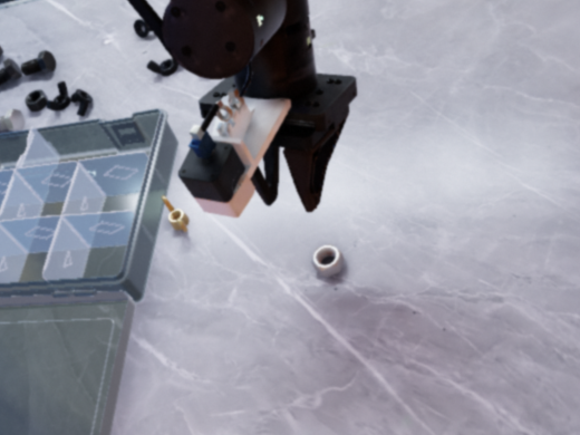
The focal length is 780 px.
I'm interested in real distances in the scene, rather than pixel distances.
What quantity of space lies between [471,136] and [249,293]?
0.238 m

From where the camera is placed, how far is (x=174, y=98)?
0.841 metres

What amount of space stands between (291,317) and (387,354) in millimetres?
87

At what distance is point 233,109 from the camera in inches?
20.34

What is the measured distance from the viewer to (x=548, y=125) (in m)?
0.678

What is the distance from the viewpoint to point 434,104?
72.9 cm

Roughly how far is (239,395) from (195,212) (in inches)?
7.73

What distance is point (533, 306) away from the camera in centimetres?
58.7

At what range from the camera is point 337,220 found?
68.3 cm

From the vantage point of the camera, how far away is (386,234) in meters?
0.660

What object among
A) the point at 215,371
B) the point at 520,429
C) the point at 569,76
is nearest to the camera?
the point at 520,429

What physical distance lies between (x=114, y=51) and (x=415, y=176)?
0.431 m

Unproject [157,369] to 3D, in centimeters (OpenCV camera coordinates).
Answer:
(-11.1, 12.7, 64.8)

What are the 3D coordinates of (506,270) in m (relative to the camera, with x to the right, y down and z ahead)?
(0.166, 0.041, 0.610)

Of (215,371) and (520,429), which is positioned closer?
(520,429)

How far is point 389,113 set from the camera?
2.422 feet

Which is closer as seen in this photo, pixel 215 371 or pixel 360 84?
pixel 215 371
